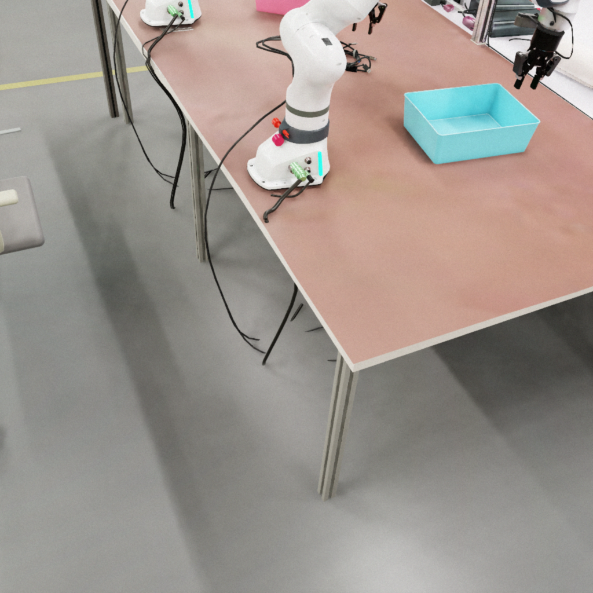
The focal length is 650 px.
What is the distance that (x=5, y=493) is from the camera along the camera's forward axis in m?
1.830

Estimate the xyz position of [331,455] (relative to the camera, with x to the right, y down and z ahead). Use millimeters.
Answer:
(91, 414, 1686)

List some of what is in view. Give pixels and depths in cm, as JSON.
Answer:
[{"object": "blue box", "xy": [458, 119], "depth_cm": 200.7}]

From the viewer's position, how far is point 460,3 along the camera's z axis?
269.3 centimetres

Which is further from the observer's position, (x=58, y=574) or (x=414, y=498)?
(x=414, y=498)

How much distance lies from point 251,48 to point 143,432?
4.483ft

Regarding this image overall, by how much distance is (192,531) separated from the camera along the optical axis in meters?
1.779

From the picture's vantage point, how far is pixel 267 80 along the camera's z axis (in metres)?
2.135

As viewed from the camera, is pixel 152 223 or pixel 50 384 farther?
pixel 152 223

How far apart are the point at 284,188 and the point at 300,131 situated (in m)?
0.153

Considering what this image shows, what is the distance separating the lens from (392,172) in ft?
5.872

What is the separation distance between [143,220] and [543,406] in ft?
5.608

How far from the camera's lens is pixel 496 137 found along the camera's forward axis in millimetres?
1818

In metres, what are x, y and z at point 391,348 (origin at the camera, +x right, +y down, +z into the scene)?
(0.196, 0.108, 1.331)

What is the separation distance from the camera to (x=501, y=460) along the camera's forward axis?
1.987 metres

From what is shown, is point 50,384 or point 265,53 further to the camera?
point 265,53

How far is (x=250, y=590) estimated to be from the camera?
65.95 inches

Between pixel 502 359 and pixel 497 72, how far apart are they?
100.7 centimetres
